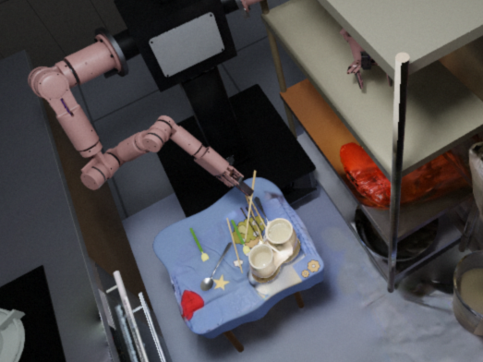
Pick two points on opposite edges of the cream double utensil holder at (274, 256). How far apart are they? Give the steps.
Physical span ≈ 18.8 cm
Edge pixels: (250, 269), (292, 226)
Span in the image = √((292 - 250)² + (269 - 226)²) = 60 px
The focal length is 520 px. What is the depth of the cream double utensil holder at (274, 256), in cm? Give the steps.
Depth = focal length · physical span / span in the image = 520 · 18.8 / 60 = 162.9 cm
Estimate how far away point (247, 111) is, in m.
2.44
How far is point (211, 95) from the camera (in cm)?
190.8
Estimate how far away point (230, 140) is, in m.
2.14
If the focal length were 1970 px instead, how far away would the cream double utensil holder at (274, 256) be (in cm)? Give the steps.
Depth = focal length · physical span / span in the image = 1970 · 18.8 / 60 = 617.3 cm
